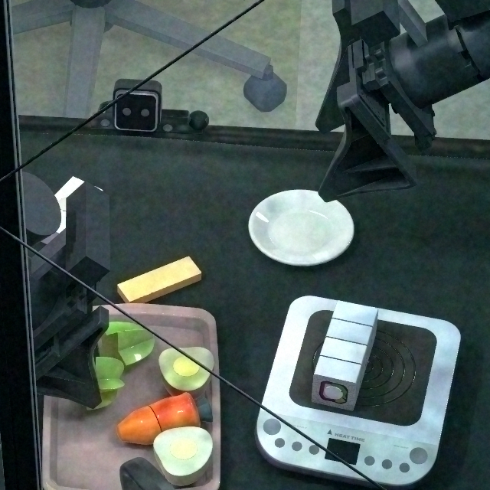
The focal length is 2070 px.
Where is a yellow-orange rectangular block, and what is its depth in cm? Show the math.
Pixel: (184, 274)
Edges: (121, 297), (197, 267)
Size in the image = √((197 − 121)² + (297 − 267)²) = 82 px
Actual size ≈ 7.7 cm
Distance = focal length × actual size ÷ size in the image = 2070 × 7.7 ÷ 82 = 194.4 cm
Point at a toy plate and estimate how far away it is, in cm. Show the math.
Pixel: (284, 231)
Edges: (249, 228), (354, 228)
Size in the image = 354 − 249 = 105 px
Actual size ≈ 9.9 cm
Distance = focal length × actual size ÷ size in the image = 2070 × 9.9 ÷ 105 = 195.2 cm
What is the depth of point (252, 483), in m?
1.74
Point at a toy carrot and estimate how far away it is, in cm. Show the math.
Pixel: (189, 413)
Edges: (118, 434), (209, 403)
Size in the image = √((209 − 118)² + (434 − 403)²) = 96 px
Actual size ≈ 8.2 cm
Distance = focal length × actual size ÷ size in the image = 2070 × 8.2 ÷ 96 = 176.8 cm
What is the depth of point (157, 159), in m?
2.01
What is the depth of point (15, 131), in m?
1.04
